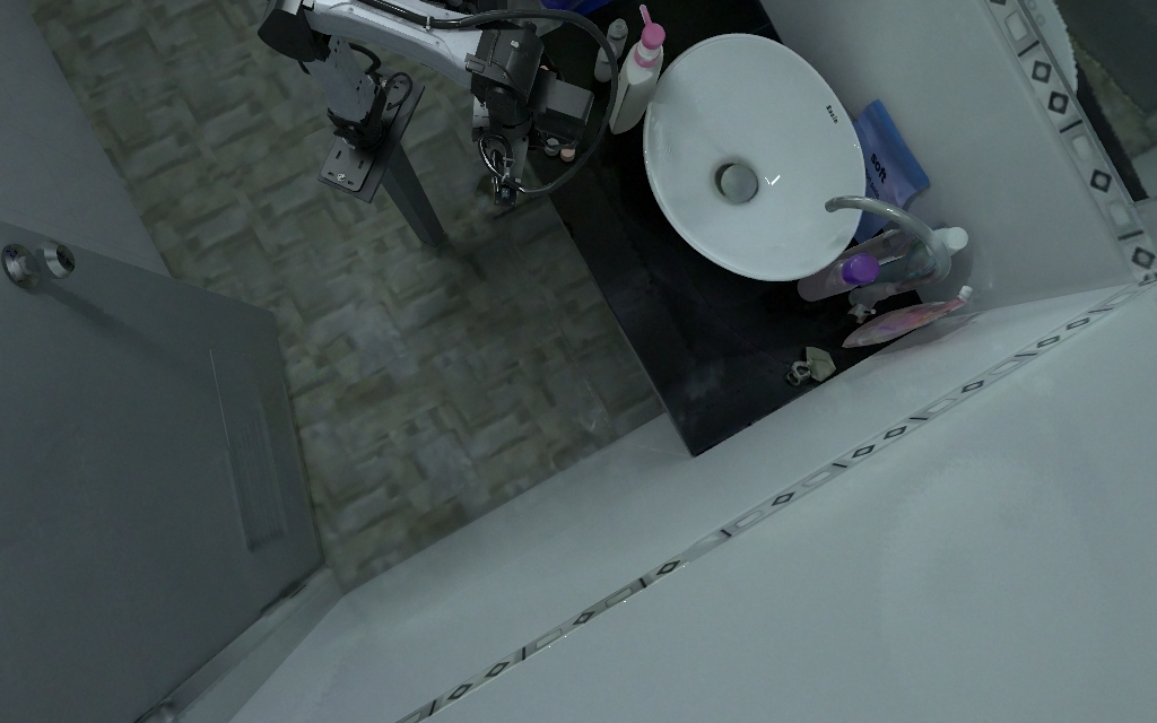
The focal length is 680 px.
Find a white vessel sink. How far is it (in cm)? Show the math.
Position in the image: (701, 123)
Edge pixels: (682, 53), (825, 267)
Size in pixels = sqrt((825 - 682)^2 + (267 - 53)^2) = 257 px
Physical size ≈ 40.2 cm
Depth = focal length * physical size / size in pixels = 680 * 40.2 / 257 = 106.4 cm
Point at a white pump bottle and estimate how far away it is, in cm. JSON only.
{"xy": [647, 57], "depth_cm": 96.7}
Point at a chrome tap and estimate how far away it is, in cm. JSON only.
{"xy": [895, 214], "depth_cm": 90.2}
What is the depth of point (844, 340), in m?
1.196
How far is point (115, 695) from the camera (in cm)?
91.5
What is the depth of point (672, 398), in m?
1.166
